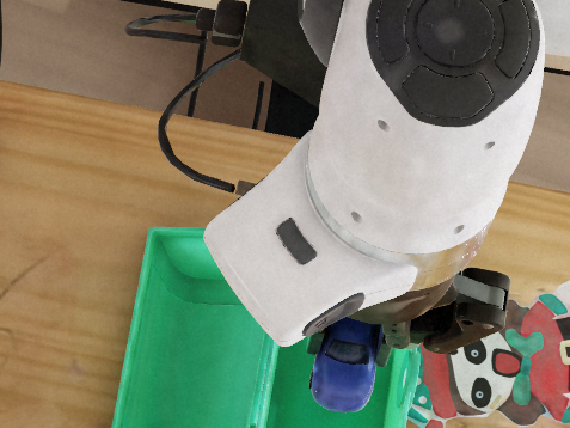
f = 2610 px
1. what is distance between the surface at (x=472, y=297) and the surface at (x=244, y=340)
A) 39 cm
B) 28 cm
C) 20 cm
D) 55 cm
C) 20 cm
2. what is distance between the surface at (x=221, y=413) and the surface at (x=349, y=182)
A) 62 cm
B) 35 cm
B) 35 cm
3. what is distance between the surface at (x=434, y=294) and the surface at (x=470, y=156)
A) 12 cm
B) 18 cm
B) 18 cm
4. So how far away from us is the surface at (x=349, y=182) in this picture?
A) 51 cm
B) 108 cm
B) 108 cm
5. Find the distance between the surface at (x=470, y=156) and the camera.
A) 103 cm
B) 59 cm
A) 103 cm
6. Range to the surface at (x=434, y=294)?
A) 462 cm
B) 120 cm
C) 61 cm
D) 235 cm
B) 120 cm
